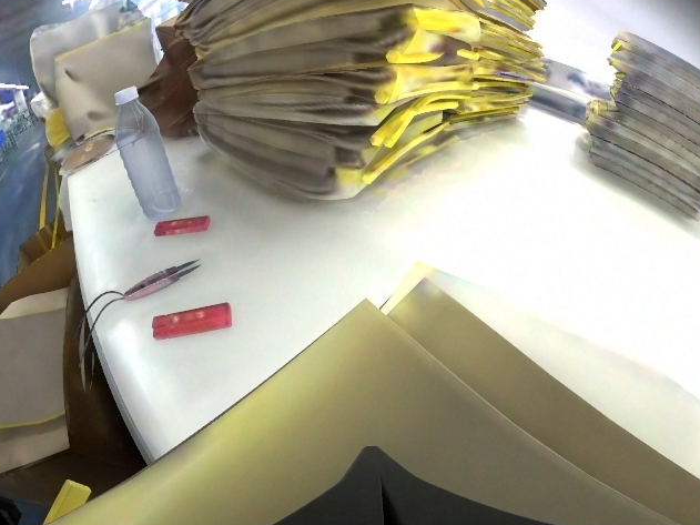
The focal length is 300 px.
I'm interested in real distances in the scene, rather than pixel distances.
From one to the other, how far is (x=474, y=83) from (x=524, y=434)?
459 millimetres

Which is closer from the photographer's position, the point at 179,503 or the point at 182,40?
the point at 179,503

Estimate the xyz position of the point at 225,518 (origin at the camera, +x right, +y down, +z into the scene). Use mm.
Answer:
(-48, 99, 81)

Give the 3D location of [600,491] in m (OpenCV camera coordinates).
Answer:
(0.112, 0.106, 0.076)

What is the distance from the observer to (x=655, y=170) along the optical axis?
407mm

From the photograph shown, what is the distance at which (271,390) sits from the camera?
0.124 metres

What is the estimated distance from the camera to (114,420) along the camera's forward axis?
44.5 cm

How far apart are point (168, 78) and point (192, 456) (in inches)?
32.37

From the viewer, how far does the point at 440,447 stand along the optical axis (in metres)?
0.105

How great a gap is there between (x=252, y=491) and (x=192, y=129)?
2.349 ft

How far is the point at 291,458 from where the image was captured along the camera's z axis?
0.336 feet

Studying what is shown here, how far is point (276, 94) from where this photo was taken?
1.044 ft

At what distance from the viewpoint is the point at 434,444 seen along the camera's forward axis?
10.6 cm

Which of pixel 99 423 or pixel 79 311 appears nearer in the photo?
pixel 99 423

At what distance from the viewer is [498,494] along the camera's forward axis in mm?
87

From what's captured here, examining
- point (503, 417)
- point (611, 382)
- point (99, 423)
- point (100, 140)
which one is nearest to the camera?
point (503, 417)

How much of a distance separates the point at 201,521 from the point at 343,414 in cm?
7.7
